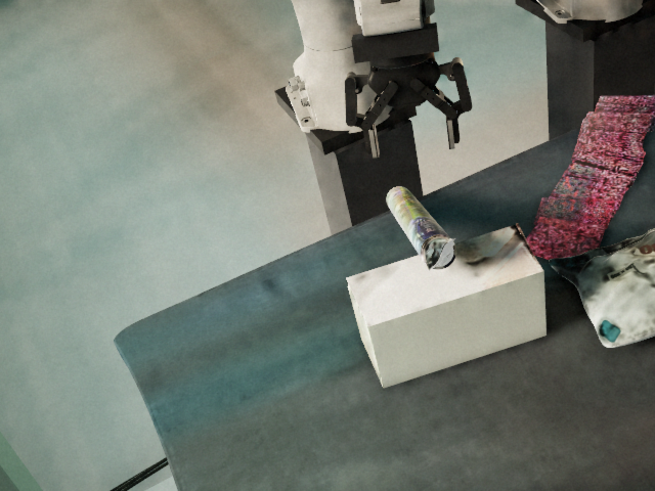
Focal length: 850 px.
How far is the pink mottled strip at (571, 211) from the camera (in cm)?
110.0
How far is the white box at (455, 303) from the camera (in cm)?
94.2
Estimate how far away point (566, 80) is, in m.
1.596
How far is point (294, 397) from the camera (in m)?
1.007
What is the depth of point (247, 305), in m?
1.140
